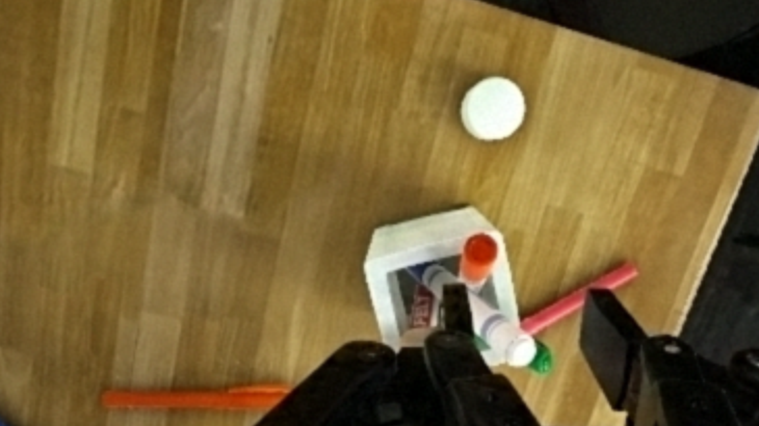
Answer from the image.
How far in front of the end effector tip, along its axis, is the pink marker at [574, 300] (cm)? 16.4 cm more.
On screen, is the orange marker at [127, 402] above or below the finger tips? In the shot, the orange marker at [127, 402] is below the finger tips.
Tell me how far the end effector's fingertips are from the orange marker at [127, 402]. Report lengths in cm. Looks like 30.6 cm.
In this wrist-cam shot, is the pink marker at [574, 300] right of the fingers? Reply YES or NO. YES
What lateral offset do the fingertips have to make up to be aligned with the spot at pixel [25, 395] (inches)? 12.3 in left, approximately.
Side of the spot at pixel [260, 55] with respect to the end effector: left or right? It's left for the spot at pixel [260, 55].
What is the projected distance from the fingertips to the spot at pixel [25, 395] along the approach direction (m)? The spot at pixel [25, 395]: 0.143 m.
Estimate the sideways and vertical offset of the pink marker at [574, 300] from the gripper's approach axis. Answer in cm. It's 6.6 cm right and 7.1 cm down.
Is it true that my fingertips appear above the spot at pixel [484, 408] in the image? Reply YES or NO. YES.
